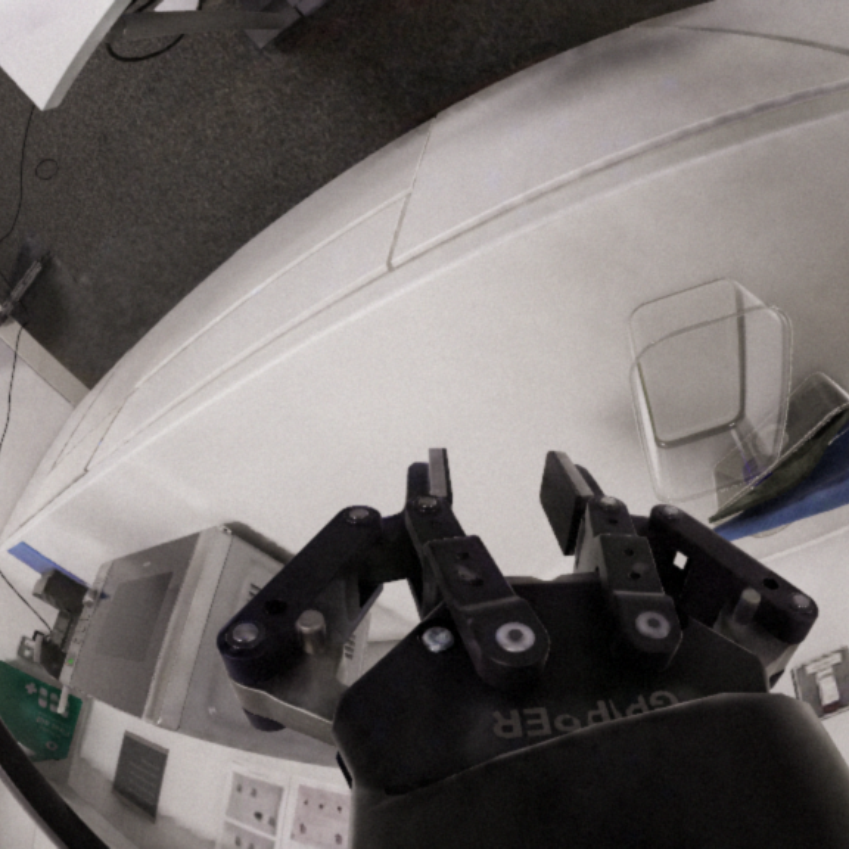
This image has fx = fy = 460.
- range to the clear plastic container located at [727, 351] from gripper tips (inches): 9.1
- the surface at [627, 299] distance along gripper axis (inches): 4.7
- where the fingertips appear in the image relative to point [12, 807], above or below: above
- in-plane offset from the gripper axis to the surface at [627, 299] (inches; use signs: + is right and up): (4.1, 2.2)
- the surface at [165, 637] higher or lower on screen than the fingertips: lower
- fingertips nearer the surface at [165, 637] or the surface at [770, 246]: surface at [770, 246]
